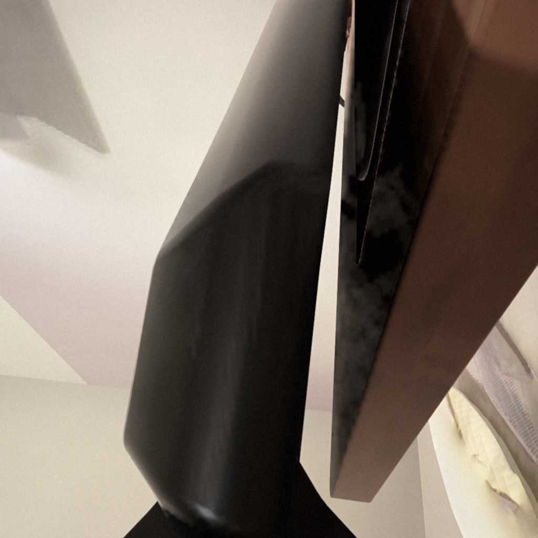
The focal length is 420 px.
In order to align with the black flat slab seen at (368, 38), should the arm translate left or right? Right.
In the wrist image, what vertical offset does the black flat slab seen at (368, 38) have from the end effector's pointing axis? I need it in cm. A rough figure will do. Up by 9 cm.
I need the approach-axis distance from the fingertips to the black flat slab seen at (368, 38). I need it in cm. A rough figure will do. 6 cm.
